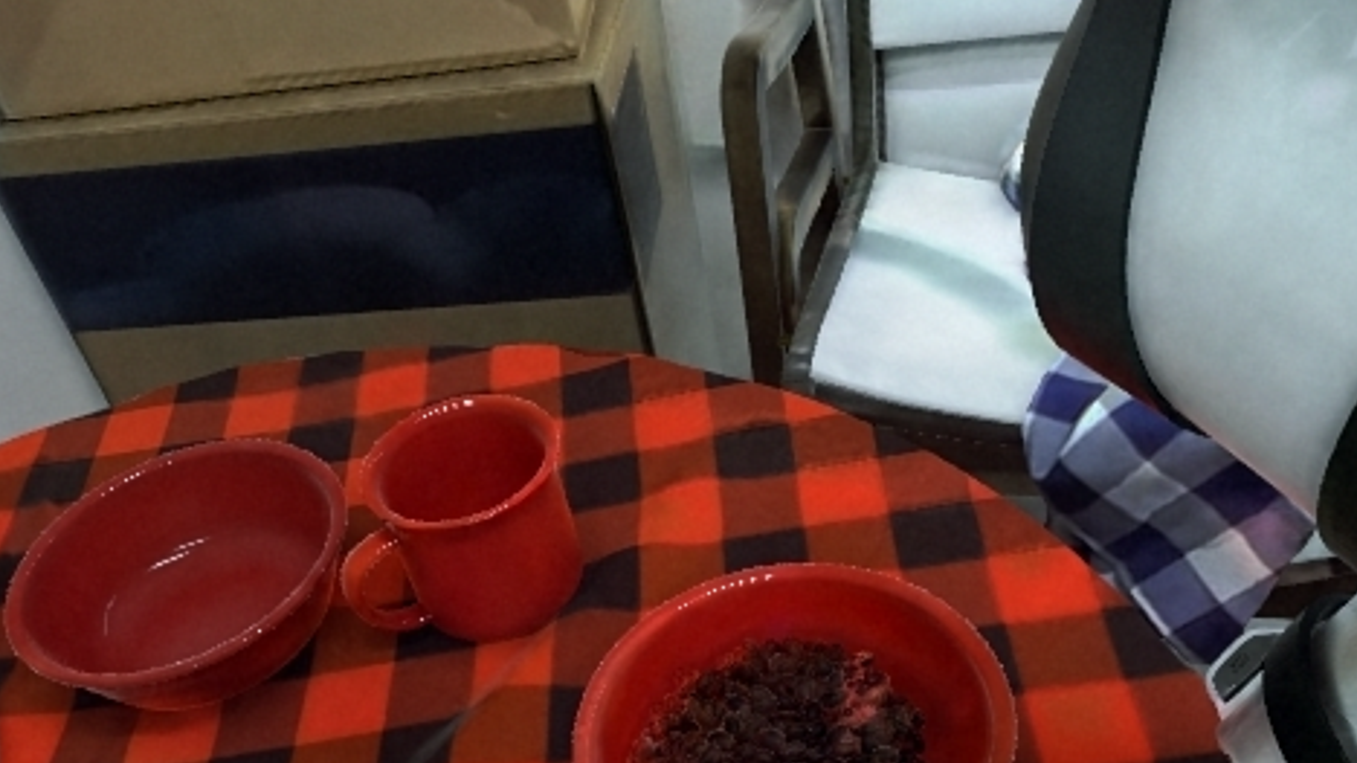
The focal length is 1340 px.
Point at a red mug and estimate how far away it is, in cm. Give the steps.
Position in the image: (485, 491)
Opposite edges: (462, 398), (462, 637)
Size in pixels = 637 - 398 = 239 px
Actual size ≈ 11.2 cm
Distance = focal length * actual size / size in pixels = 1340 * 11.2 / 239 = 62.8 cm
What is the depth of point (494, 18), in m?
1.033
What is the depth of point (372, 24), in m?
1.051
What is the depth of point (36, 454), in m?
0.809
